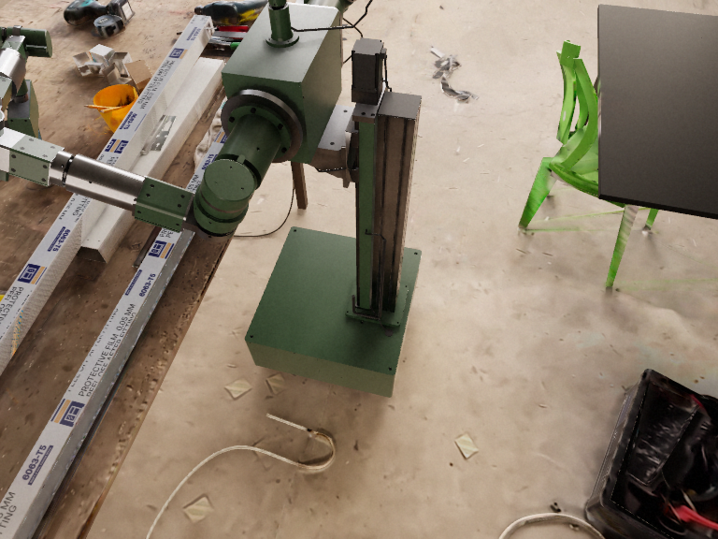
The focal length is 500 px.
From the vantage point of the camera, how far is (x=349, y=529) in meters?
1.53

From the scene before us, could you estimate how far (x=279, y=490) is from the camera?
159.0 centimetres

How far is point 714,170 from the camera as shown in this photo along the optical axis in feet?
4.63

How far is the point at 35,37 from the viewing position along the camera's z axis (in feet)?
3.19

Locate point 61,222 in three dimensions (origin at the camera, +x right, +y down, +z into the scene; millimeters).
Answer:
(-631, -100, 1025)

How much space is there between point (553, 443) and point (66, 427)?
146.6 centimetres

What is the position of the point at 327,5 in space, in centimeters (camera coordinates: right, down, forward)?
(-7.5, -62.7, 117.5)

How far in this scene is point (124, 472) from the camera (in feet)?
5.31

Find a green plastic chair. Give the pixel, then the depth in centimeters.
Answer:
(582, 164), 180.8 centimeters

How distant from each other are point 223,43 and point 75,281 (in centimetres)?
90.9

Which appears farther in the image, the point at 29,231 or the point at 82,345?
the point at 29,231

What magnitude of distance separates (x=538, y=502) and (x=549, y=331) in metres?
0.62

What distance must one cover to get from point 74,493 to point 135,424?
0.450ft

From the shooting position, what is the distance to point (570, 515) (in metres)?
1.56

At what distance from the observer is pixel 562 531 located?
5.023ft

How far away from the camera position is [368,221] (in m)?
1.28

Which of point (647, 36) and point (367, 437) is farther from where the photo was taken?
point (647, 36)

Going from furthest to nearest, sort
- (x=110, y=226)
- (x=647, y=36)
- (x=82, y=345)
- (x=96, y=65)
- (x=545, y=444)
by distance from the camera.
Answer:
(x=647, y=36) → (x=545, y=444) → (x=96, y=65) → (x=110, y=226) → (x=82, y=345)
